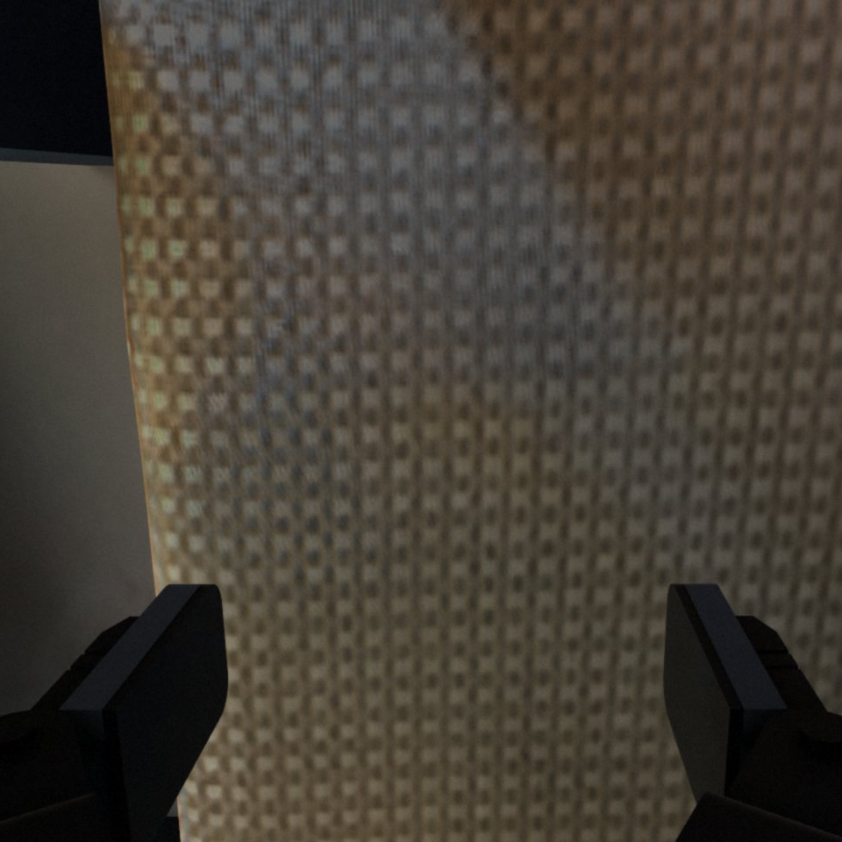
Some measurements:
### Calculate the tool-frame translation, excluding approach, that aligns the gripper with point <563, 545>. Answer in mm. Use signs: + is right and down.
(39, 101)

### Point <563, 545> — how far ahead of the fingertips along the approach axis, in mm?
281

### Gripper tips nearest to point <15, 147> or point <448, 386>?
point <448, 386>

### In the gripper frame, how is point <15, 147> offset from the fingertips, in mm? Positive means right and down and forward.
(-223, -89, 313)

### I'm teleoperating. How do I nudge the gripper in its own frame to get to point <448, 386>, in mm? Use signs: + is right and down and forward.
(-16, 20, 282)

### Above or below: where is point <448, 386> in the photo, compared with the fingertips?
above

